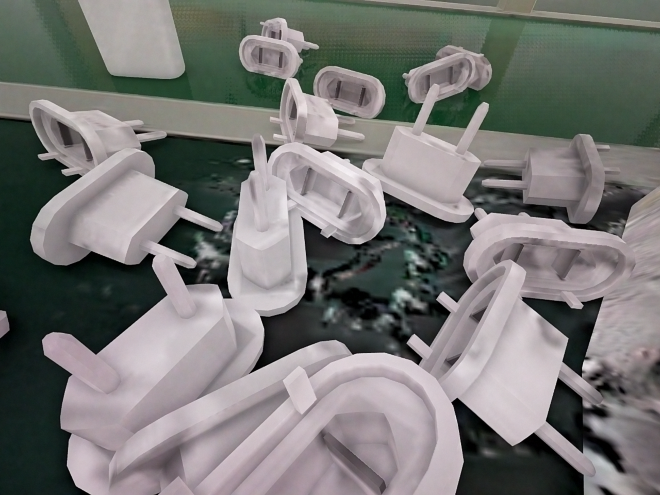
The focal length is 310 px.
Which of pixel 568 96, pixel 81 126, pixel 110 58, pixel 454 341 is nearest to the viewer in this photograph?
pixel 454 341

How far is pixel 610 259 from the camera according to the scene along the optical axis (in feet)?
0.31

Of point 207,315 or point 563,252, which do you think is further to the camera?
point 563,252

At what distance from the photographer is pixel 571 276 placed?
0.10 meters

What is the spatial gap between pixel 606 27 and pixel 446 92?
43.8cm

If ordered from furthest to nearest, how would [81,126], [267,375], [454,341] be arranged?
[81,126] > [454,341] > [267,375]

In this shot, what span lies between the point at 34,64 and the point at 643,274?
13.82 inches

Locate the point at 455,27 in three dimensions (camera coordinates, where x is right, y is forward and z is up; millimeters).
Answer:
(154, 379, 269)

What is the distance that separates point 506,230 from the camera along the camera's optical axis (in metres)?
0.09

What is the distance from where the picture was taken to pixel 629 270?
0.301ft

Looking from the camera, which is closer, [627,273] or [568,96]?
[627,273]

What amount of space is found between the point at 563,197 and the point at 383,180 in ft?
0.23

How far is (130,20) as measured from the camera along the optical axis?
0.615 ft

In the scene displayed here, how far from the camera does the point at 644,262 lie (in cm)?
9.6

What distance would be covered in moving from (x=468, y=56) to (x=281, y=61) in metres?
0.13

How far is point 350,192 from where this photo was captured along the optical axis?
0.11 meters

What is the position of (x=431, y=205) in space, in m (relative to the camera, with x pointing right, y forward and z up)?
(0.038, 0.115, 0.015)

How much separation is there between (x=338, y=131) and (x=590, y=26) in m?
0.53

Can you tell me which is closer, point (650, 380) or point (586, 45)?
point (650, 380)

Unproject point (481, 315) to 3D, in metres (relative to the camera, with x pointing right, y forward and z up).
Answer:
(0.041, 0.085, -0.019)

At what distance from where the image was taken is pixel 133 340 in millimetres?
61

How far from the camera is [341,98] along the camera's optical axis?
200 mm

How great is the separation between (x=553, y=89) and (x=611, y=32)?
1.025ft
